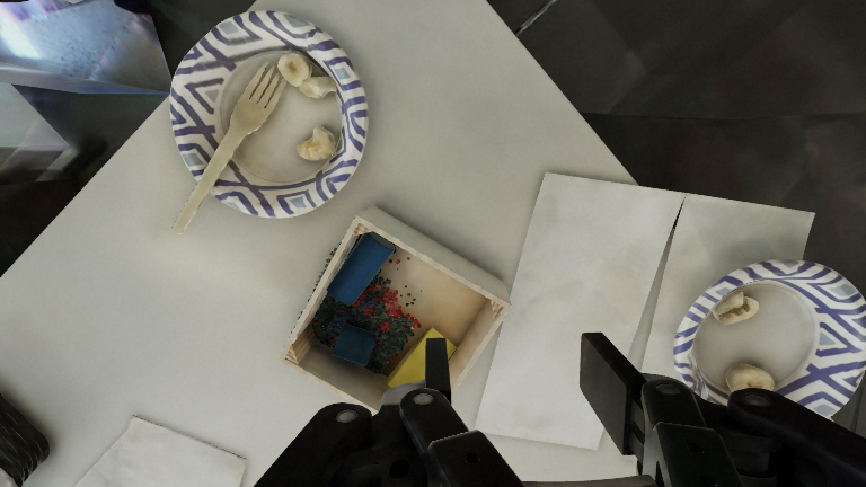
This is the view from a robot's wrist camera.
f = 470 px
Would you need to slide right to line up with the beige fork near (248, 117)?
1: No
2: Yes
1

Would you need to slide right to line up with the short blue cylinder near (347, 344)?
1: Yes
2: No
2

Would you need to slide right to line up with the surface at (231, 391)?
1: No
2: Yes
1

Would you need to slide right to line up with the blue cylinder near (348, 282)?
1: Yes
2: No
2

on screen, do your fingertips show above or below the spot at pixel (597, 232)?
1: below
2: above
1

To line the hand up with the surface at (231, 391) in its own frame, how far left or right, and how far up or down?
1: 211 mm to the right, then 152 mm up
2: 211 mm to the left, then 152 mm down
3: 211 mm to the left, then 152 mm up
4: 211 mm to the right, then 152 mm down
2

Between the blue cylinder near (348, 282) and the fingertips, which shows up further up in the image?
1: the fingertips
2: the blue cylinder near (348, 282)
2

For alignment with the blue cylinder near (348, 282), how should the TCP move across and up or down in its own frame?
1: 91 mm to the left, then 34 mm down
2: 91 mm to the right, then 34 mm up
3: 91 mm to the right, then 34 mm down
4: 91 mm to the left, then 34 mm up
1

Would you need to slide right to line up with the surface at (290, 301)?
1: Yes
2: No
2

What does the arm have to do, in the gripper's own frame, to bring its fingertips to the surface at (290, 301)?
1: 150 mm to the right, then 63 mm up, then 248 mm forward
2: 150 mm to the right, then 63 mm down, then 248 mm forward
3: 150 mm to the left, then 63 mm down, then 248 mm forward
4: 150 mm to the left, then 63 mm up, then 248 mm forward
3

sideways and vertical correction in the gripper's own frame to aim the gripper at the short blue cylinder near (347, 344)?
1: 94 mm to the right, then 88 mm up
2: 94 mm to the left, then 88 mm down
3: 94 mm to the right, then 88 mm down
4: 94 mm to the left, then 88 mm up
2

